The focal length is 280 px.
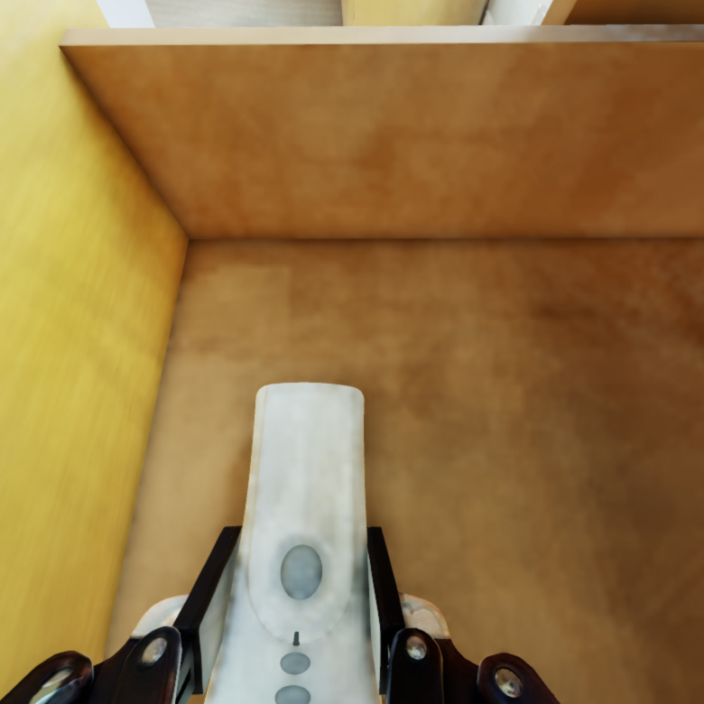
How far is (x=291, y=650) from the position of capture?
89 millimetres

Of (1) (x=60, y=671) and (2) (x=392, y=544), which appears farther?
(2) (x=392, y=544)

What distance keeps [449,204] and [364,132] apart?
0.07 meters

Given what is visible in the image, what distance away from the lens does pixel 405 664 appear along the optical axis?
6.9cm

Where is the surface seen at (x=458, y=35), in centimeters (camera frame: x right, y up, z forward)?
(3.9, 12.0, 10.6)

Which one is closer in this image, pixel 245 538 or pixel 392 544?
pixel 245 538

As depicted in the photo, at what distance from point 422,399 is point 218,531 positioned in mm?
128

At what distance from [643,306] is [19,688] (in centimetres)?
31.3

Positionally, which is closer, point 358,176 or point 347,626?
point 347,626

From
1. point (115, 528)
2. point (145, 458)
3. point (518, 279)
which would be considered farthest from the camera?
point (518, 279)

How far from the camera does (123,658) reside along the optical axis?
0.07 m

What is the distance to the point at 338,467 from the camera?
10.9 centimetres

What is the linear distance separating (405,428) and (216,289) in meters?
0.15

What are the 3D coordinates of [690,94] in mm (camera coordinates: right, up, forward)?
(142, 111, 129)

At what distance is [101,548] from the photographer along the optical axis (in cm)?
11.9

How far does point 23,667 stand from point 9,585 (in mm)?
31

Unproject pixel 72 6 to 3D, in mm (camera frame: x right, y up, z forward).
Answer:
(-111, 137, 96)

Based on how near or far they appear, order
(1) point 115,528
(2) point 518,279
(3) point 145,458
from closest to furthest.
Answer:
(1) point 115,528 < (3) point 145,458 < (2) point 518,279

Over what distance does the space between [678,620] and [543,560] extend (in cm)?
6.0

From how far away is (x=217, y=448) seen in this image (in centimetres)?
15.1

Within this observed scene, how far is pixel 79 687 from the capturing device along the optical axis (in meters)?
0.06

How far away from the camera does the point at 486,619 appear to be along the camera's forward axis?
14.1 cm

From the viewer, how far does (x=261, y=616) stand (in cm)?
9.0
